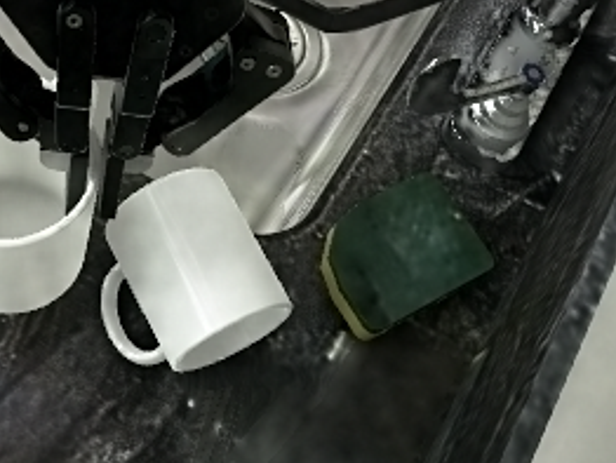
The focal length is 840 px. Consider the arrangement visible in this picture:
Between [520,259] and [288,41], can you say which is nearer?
[288,41]

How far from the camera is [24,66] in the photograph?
0.314 meters

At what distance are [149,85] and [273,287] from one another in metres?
0.150

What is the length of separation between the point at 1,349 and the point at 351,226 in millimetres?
209

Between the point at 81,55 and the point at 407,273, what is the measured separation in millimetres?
263

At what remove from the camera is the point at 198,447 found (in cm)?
43.2

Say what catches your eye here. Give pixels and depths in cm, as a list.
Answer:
- green yellow sponge (417,269): 49.7 cm
- tap handle (431,97): 47.8 cm

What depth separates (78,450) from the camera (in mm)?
412

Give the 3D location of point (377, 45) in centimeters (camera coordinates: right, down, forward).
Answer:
(5.8, -16.0, 78.6)

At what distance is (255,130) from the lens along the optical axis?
28.11 inches

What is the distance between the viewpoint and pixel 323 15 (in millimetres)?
218

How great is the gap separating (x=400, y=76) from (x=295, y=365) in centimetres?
22.0

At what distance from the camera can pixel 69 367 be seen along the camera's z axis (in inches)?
16.95

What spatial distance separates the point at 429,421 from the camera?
478mm

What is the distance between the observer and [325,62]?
2.535ft

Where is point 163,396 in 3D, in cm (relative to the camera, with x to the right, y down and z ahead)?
(-7.7, 8.8, 43.9)
